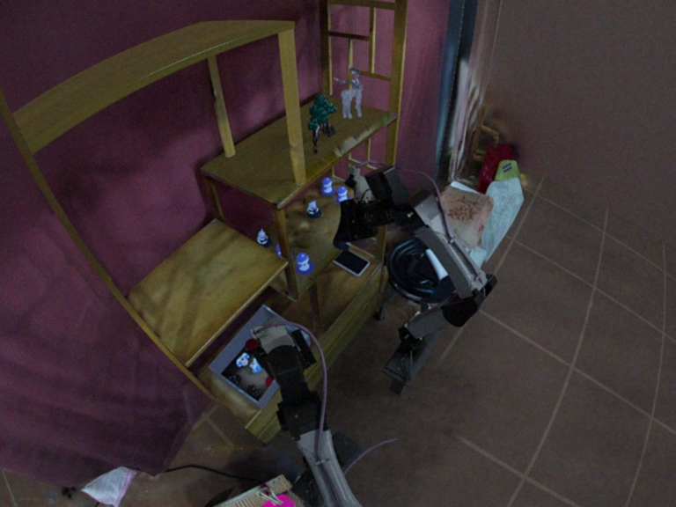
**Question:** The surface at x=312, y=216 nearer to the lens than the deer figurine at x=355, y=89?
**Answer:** No

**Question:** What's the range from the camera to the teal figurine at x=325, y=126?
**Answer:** 708 millimetres

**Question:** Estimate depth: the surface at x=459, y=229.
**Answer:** 1579 millimetres

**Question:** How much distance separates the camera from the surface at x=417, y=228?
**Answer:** 680 millimetres

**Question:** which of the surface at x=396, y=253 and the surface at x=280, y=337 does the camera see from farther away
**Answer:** The surface at x=396, y=253

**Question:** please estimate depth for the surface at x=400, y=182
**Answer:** 709 millimetres

